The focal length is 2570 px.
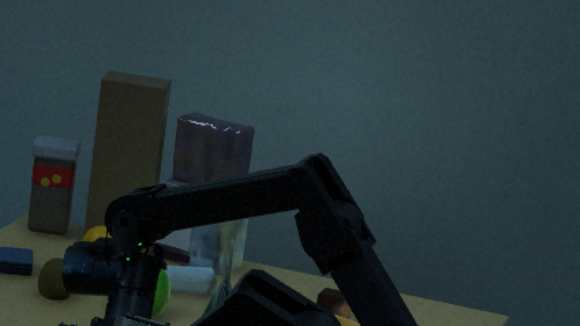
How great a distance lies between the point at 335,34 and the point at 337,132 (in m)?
0.174

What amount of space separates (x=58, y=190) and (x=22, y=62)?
0.733 m

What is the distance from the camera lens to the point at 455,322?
3.822m

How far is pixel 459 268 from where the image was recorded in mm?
4488

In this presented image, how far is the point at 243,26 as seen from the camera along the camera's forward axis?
14.797ft

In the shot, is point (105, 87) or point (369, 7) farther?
point (369, 7)

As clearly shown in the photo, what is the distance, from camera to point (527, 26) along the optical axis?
4.364 meters

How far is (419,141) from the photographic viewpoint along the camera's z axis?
4.461 m

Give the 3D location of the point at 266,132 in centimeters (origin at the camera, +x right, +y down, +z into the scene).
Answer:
(-4.1, -5.3, 453.9)

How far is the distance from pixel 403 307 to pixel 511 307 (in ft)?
4.709

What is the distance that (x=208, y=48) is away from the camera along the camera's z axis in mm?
4538

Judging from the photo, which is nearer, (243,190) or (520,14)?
(243,190)

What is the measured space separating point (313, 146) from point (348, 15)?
0.244 meters

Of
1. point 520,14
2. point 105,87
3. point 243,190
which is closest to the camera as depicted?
point 243,190

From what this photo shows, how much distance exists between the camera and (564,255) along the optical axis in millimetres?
4428

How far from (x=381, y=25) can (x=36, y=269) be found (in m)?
0.917

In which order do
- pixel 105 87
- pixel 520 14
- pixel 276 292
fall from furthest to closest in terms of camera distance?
1. pixel 520 14
2. pixel 105 87
3. pixel 276 292

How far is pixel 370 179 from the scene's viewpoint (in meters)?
4.501

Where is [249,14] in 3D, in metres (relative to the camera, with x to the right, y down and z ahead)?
(-0.072, -0.261, 4.503)

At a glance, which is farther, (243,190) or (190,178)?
(190,178)

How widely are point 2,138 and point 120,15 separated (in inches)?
13.13

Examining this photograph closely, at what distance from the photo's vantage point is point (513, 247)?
4.451 meters

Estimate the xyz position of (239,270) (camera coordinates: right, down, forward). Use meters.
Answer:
(-0.077, 0.165, 3.932)
